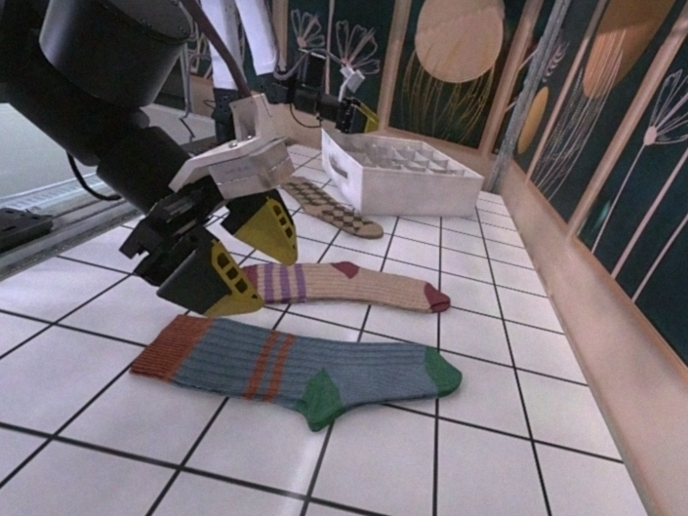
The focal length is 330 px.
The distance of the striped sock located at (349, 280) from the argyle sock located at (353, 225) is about 191 mm.
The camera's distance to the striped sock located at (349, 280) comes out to 494 mm.
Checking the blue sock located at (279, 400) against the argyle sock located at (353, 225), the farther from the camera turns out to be the argyle sock.
